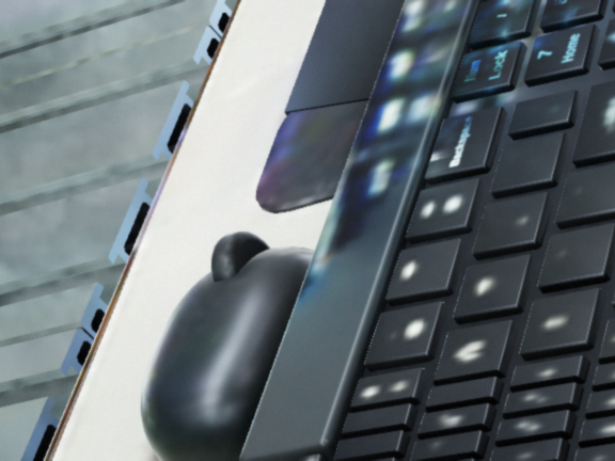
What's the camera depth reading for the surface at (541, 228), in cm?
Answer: Somewhere near 55.7 cm.
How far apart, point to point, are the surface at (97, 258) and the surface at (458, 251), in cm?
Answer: Best guess: 14.1 cm.
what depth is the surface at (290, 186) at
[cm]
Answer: 65.0 cm from the camera.
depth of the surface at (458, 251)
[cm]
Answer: Roughly 56.4 cm from the viewpoint.
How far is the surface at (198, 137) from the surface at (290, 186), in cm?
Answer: Just about 5.1 cm.
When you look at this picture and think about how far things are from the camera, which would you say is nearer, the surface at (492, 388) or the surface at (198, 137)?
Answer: The surface at (492, 388) is closer.
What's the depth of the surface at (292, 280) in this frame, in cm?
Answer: 58.6 cm, roughly.
